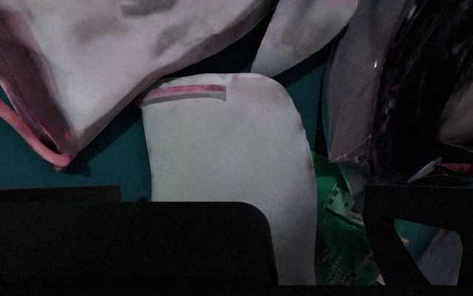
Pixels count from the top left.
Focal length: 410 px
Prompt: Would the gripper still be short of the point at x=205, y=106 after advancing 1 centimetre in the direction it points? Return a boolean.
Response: true

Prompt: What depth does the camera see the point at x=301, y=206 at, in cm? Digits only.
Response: 17.2

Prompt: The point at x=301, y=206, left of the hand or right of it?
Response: right

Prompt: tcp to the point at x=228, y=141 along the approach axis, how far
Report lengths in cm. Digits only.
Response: 3.0

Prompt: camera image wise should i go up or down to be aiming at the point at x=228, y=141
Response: up

